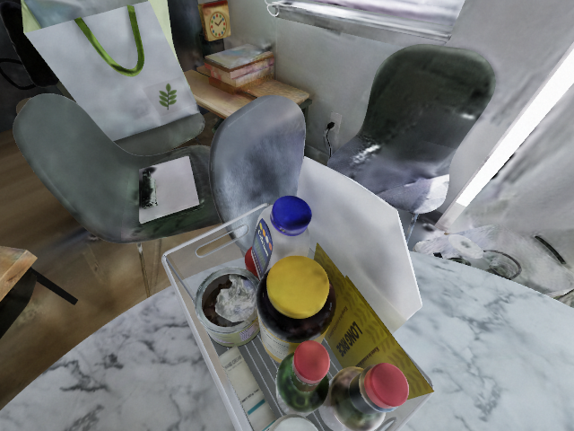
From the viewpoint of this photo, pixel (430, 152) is one hundred eleven centimetres away.
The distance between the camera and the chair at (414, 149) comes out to one hundred thirteen centimetres.
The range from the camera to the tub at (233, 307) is thirty-three centimetres.
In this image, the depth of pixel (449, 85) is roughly one hundred two centimetres.
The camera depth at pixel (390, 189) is ninety-six centimetres.
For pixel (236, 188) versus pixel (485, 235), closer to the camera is pixel (236, 188).
